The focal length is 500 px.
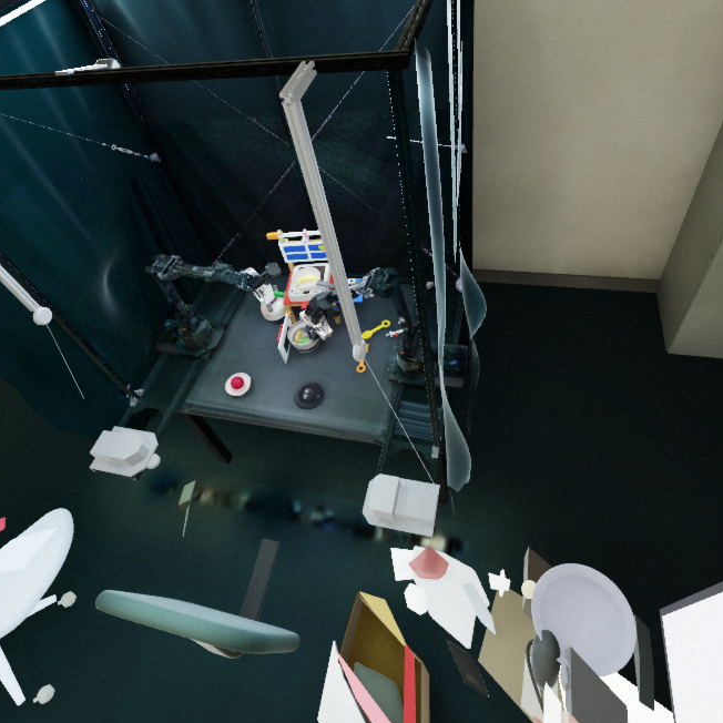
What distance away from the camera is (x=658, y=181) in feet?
7.511

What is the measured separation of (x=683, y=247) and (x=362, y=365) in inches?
67.85

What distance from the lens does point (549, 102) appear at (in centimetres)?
209.8

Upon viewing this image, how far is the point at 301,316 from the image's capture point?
6.244 feet

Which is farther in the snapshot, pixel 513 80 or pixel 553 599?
pixel 513 80

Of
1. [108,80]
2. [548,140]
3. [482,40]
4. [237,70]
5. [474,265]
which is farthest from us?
[474,265]

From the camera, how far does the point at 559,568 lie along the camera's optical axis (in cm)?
121.0

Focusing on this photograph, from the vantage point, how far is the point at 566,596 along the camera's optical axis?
123.0 centimetres

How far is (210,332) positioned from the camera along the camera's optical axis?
2104mm

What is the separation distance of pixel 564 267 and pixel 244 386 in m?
1.973

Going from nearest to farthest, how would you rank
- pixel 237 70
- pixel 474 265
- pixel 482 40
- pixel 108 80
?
pixel 237 70 → pixel 108 80 → pixel 482 40 → pixel 474 265

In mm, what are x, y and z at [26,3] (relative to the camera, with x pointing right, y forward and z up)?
(-945, 1297, 1007)

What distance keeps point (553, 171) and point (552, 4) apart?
76.2 centimetres

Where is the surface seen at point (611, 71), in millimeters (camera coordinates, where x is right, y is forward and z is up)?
(1034, 1934, 1201)

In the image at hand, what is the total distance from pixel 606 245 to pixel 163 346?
91.03 inches

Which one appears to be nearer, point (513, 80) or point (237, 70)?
point (237, 70)

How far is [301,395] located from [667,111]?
193.8cm

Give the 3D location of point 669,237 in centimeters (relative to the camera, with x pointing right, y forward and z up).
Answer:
(159.7, 253.6, 65.0)

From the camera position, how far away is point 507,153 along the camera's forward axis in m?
2.350

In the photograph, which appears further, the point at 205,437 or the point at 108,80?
the point at 205,437

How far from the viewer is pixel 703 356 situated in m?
2.529

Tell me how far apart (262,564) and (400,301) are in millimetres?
1079

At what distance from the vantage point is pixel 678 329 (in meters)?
2.431
